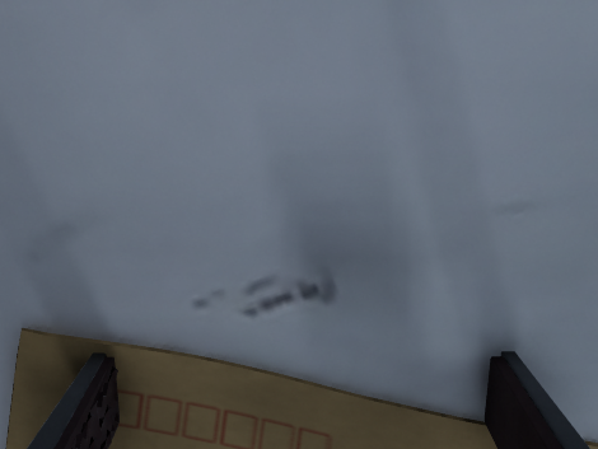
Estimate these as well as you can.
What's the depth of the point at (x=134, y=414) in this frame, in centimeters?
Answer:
about 17 centimeters
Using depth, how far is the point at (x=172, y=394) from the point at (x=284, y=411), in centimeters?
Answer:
about 3 centimeters
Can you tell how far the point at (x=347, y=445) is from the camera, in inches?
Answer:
about 7 inches
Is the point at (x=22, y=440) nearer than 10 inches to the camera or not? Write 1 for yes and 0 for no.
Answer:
1
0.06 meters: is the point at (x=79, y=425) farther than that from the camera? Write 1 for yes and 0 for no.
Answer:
1
